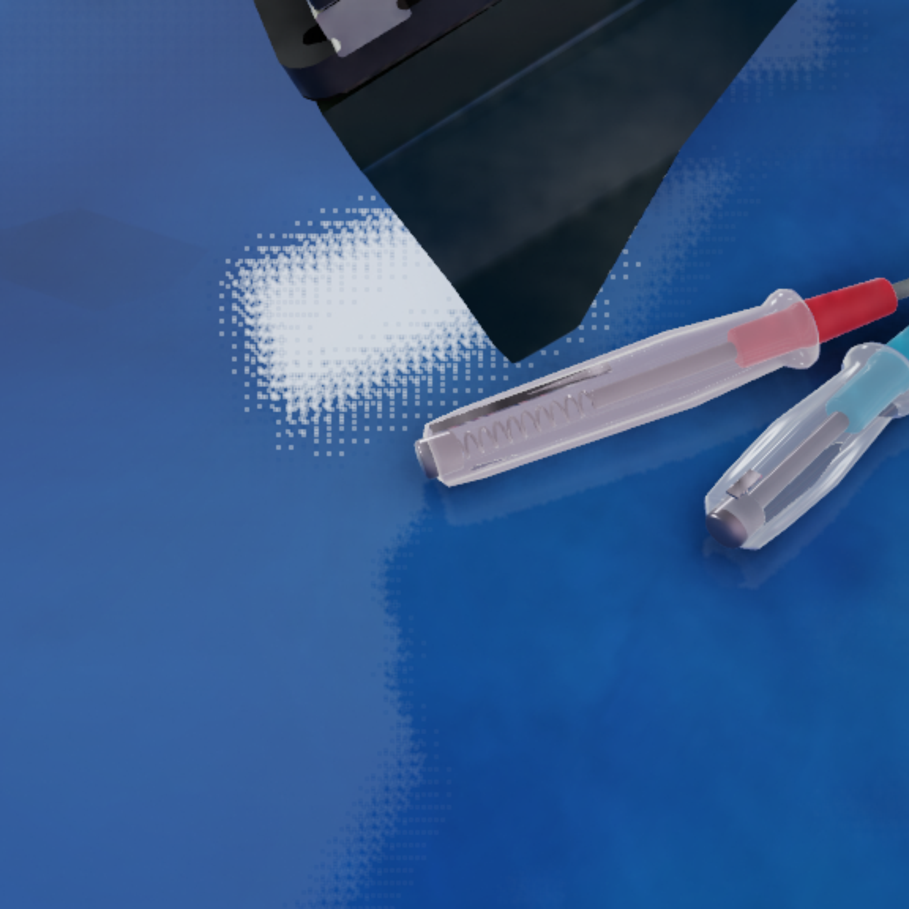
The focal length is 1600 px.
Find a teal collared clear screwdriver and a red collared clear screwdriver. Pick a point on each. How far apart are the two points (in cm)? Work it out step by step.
Teal collared clear screwdriver: pixel (835, 411), depth ≈ 25.5 cm
Red collared clear screwdriver: pixel (785, 327), depth ≈ 26.8 cm
Offset across the image ≈ 1.5 cm
Depth offset = 26.8 − 25.5 = 1.3 cm
Straight-line distance = √(offset across the image² + depth offset²) = √(1.5² + 1.3²) = 2.0 cm
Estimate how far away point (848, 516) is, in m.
0.256
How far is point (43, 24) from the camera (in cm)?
39.5
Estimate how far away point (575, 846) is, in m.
0.229
